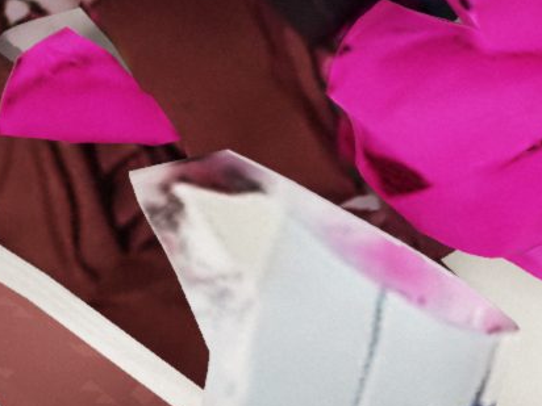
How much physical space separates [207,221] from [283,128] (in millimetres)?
88

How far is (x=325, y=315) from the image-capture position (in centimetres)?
9.4

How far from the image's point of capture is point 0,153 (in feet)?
0.606

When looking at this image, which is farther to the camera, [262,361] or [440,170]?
[440,170]

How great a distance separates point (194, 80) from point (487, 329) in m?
0.099

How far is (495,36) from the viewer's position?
150 millimetres

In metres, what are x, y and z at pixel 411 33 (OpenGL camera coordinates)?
(0.030, 0.036, -0.159)

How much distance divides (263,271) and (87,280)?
11.1cm

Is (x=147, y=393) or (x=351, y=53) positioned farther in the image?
(x=147, y=393)

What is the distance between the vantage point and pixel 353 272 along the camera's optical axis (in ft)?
0.298

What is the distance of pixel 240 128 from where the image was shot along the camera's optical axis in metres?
0.177

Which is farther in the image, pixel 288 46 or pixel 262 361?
pixel 288 46

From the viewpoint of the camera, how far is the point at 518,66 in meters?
0.151

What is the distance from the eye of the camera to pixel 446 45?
0.512ft

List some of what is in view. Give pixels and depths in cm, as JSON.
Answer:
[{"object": "light blue scrap", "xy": [316, 310], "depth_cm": 9.3}]

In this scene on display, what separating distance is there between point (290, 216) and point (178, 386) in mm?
115

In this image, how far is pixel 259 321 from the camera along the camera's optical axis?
9.5cm

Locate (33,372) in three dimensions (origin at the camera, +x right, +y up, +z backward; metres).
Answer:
(-0.062, -0.044, -0.199)
